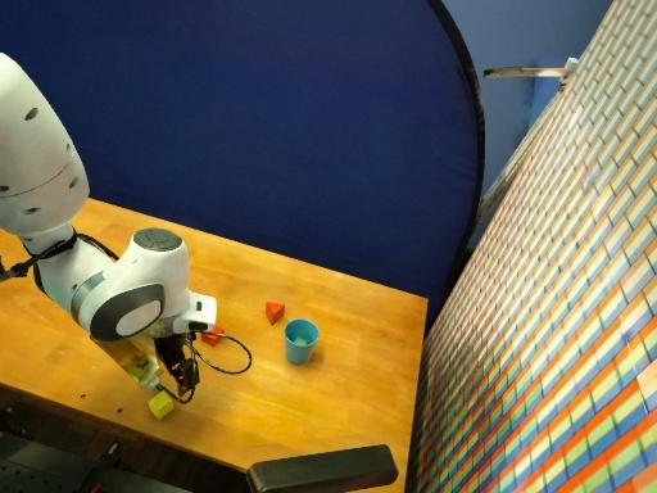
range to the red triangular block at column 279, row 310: 1098 mm
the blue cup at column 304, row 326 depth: 1037 mm
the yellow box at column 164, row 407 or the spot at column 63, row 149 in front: the spot at column 63, row 149
